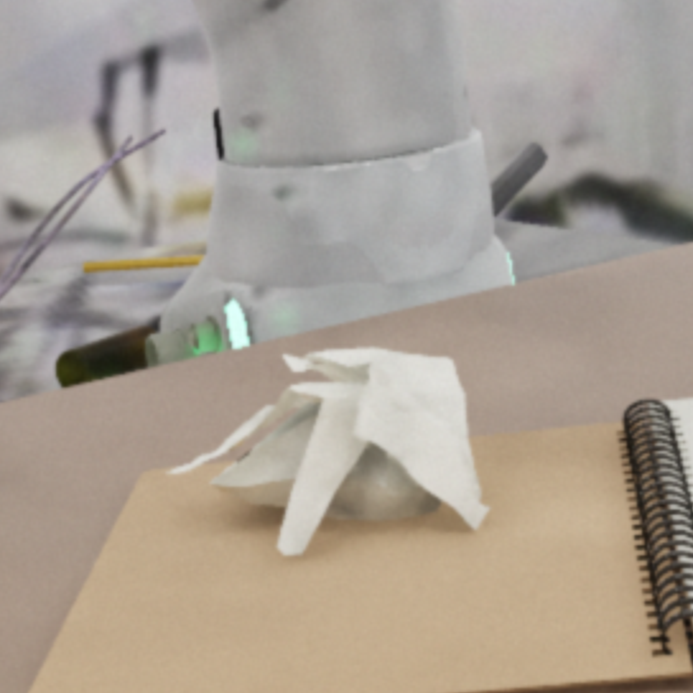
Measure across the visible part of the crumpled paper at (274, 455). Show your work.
Real span ≈ 7.6 cm
Edges: (168, 471), (465, 429)
Apparent span = √((465 − 168)² + (471 − 429)²) = 300 px
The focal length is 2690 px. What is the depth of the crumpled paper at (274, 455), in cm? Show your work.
Distance = focal length × real span / apparent span = 2690 × 7.6 / 300 = 68.1 cm
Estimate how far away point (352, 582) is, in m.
0.621
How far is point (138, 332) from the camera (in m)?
1.288
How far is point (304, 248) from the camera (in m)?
1.147
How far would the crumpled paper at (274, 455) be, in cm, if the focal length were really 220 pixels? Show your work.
Distance = focal length × real span / apparent span = 220 × 7.6 / 300 = 5.6 cm
